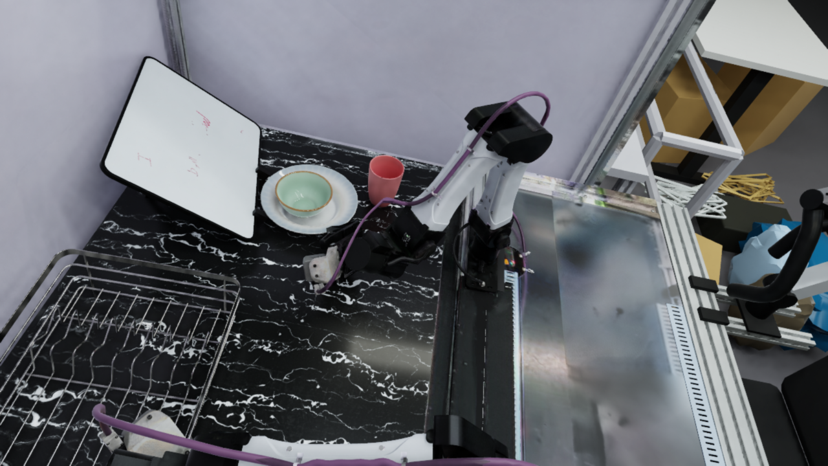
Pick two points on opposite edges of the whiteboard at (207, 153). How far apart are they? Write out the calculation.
Actual size: about 32.2 cm
Opposite edges: (119, 114), (265, 179)
Size in the image = sqrt((265 - 119)^2 + (179 - 114)^2) = 160 px
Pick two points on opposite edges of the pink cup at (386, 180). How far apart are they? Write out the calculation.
Actual size: about 7.4 cm
Opposite edges: (368, 180), (400, 180)
Size in the image = 400 - 368 = 32 px
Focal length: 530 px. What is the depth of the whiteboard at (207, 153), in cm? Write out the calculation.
Distance = focal length * actual size / size in the image = 530 * 32.2 / 160 = 106.7 cm
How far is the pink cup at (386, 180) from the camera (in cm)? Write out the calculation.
Distance = focal length * actual size / size in the image = 530 * 7.4 / 32 = 122.6 cm
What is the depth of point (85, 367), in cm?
87.6
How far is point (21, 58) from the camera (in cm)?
79.1
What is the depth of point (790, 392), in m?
1.22
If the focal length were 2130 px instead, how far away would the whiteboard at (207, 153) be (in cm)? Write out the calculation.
Distance = focal length * actual size / size in the image = 2130 * 32.2 / 160 = 428.7 cm
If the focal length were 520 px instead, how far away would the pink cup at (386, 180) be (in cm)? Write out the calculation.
Distance = focal length * actual size / size in the image = 520 * 7.4 / 32 = 120.2 cm
